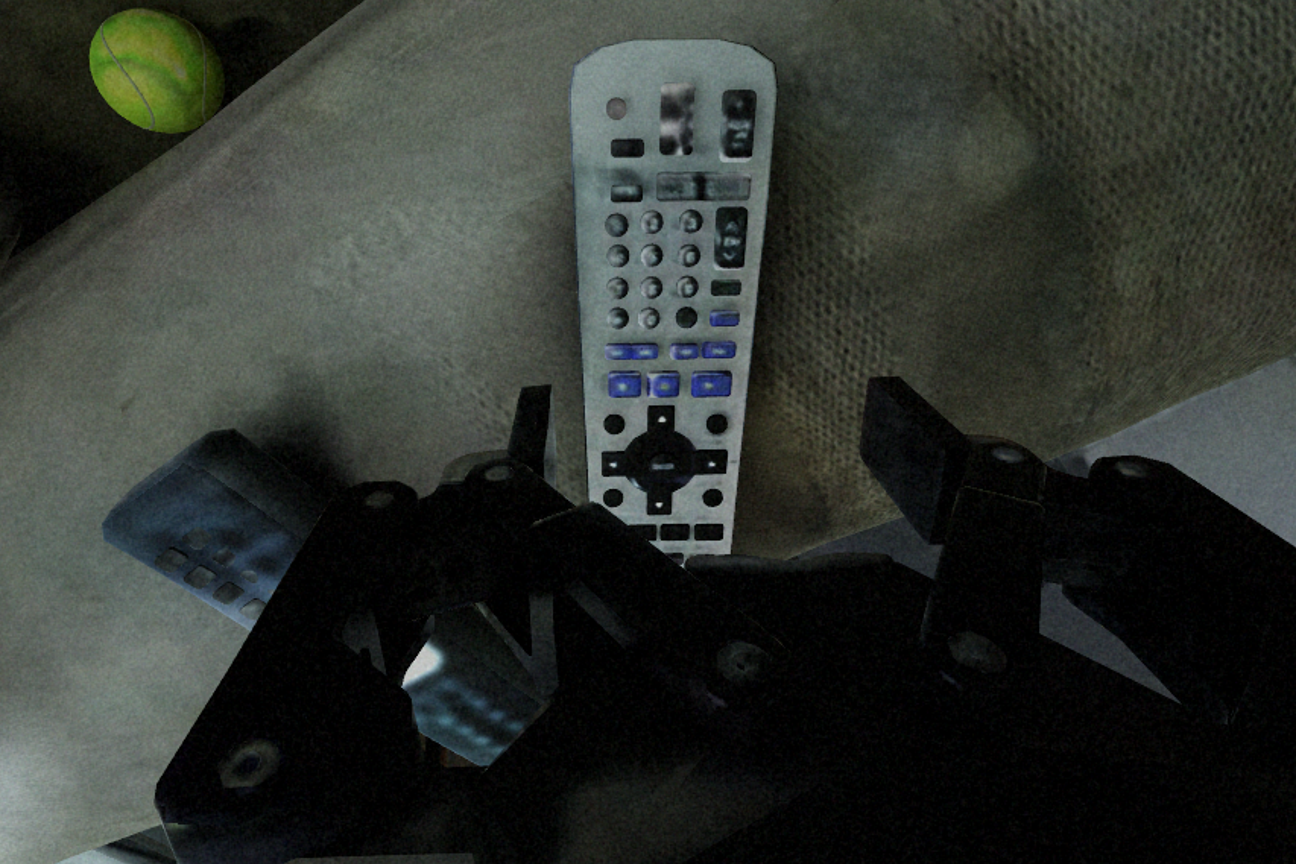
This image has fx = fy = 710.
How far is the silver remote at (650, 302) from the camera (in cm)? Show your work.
Physical span ≈ 4.9 cm
Endpoints: (577, 302), (758, 302)
Span in the image = 758 - 577 = 181 px
Depth = focal length · physical span / span in the image = 710 · 4.9 / 181 = 19.2 cm
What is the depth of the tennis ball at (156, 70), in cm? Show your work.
Physical span ≈ 6.2 cm
Endpoints: (131, 122), (183, 18)
Span in the image = √((183 - 131)² + (122 - 18)²) = 116 px
Depth = focal length · physical span / span in the image = 710 · 6.2 / 116 = 37.9 cm
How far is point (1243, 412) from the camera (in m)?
0.320
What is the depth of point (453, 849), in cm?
7.0
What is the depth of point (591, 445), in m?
0.213
